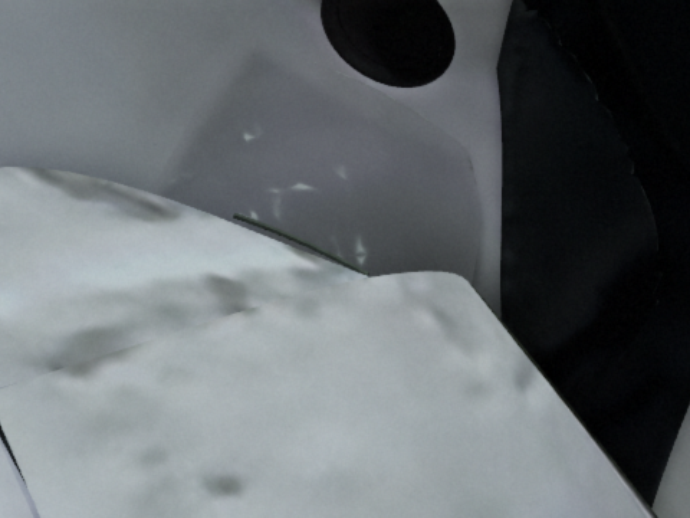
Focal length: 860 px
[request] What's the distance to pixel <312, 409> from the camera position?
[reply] 9.2 in
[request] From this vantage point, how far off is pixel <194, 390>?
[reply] 8.9 in
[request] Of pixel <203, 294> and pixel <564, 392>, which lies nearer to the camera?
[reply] pixel <203, 294>
